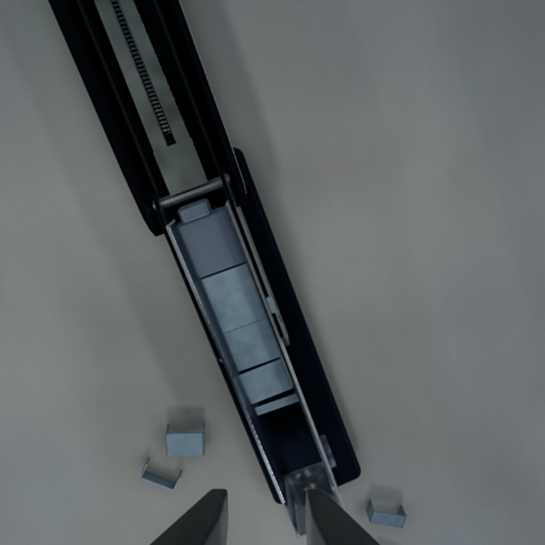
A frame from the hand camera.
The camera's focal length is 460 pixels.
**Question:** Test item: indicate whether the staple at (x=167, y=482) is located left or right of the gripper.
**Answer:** left

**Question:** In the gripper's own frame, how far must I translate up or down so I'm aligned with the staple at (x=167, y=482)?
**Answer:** down: 0.028 m

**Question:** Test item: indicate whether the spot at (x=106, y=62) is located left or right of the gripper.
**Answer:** left

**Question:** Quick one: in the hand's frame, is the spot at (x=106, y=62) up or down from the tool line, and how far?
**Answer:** up: 0.104 m

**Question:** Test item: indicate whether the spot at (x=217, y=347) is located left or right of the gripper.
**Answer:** left

